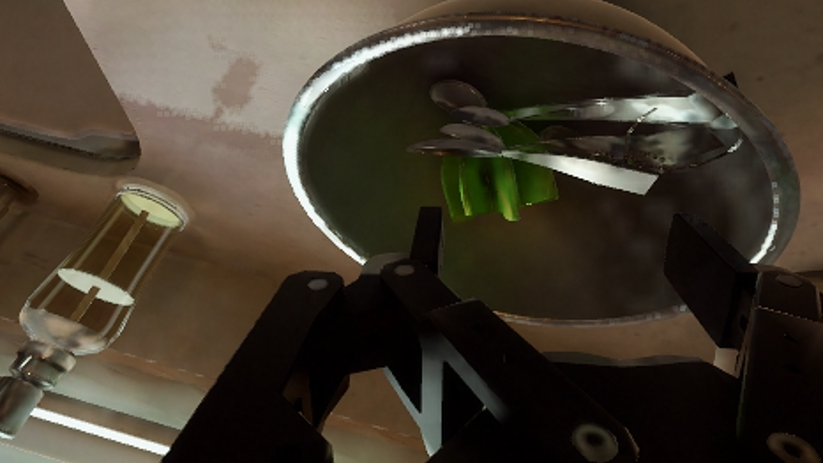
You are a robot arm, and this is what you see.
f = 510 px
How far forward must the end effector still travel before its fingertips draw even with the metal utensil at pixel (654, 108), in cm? The metal utensil is 3.1 centimeters ahead.
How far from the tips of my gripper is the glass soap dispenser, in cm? The glass soap dispenser is 37.0 centimeters away.
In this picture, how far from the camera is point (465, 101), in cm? Close to 26.4 centimeters.
